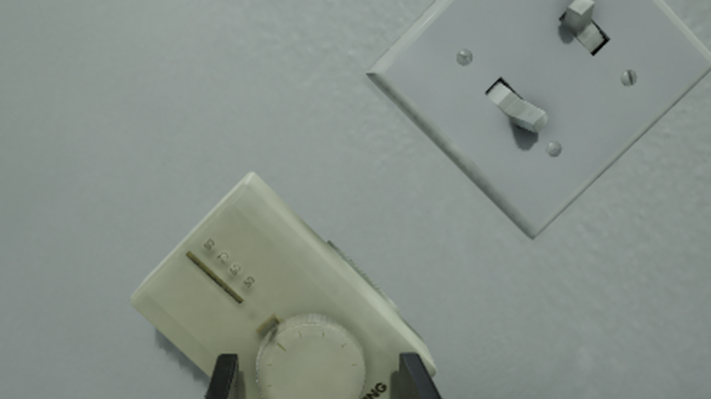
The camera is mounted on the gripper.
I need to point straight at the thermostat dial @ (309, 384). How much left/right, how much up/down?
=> 0.3 cm left, 0.9 cm down
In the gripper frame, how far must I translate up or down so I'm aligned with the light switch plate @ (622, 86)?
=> 10.9 cm up
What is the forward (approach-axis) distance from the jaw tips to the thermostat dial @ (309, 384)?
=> 0.5 cm
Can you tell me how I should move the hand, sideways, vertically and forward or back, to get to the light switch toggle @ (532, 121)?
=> 9.4 cm right, 9.3 cm up, 3.8 cm forward
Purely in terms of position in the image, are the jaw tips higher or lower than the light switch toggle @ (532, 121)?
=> lower
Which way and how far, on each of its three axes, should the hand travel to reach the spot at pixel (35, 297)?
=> 13.6 cm left, 0.7 cm up, 5.4 cm forward
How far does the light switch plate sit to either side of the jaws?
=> 14.0 cm right
